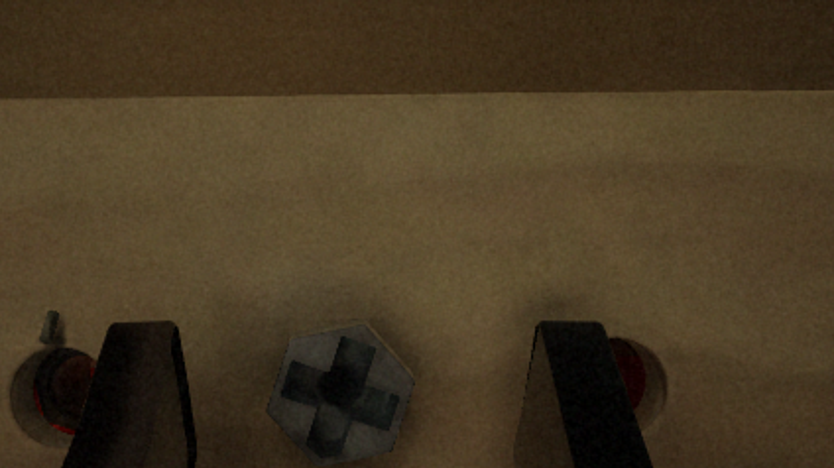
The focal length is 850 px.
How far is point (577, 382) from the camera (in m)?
0.082
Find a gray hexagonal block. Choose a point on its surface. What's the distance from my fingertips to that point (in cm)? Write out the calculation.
Where the fingertips would meet: pixel (354, 380), depth: about 9.9 cm
Gray hexagonal block: pixel (349, 378), depth: about 12.0 cm
Forward = object depth - fingertip depth = 12.0 - 9.9 = 2.1 cm
Right of the fingertips: about 0.0 cm
Down from the fingertips: about 0.1 cm
Straight-line distance = sqrt(forward^2 + right^2 + down^2) = sqrt(2.1^2 + 0.0^2 + 0.1^2) = 2.1 cm
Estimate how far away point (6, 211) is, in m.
0.122
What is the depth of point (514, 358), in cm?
12.3
